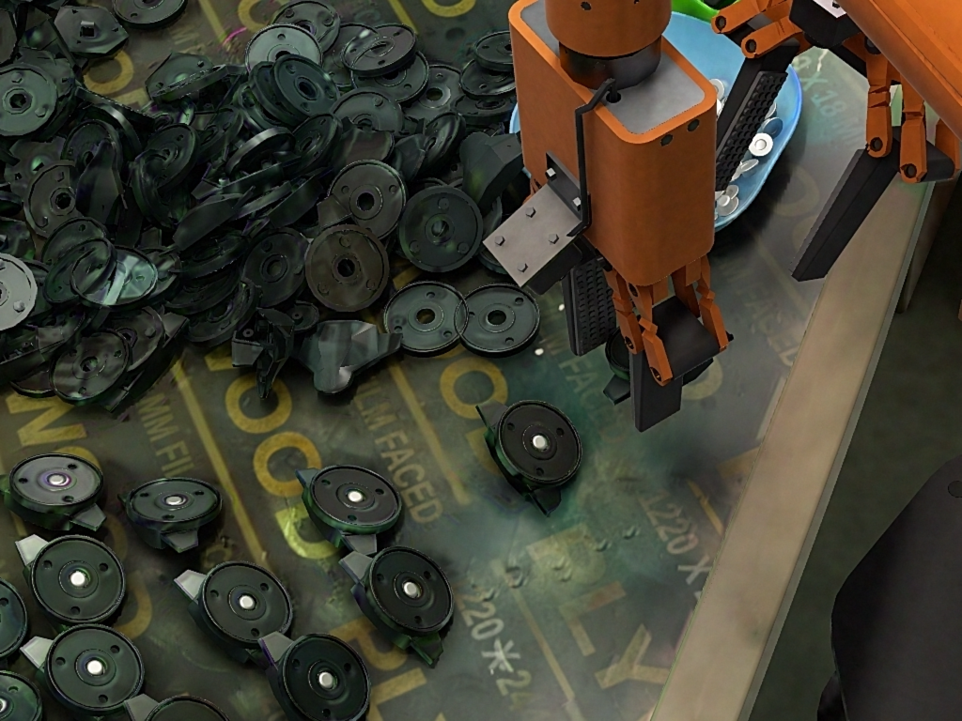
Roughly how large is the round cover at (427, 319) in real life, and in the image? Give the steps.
True size ≈ 4.4 cm
Opposite edges: (382, 319), (468, 319)
Size in pixels = 468 - 382 = 86 px
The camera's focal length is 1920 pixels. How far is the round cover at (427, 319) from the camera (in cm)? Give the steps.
Distance from the camera = focal length * true size / size in pixels = 1920 * 4.4 / 86 = 98.2 cm
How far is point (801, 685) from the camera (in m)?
1.617
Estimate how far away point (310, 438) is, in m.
0.932
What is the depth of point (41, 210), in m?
1.019
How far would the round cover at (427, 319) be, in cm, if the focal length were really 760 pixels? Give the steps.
Distance from the camera = focal length * true size / size in pixels = 760 * 4.4 / 86 = 38.9 cm
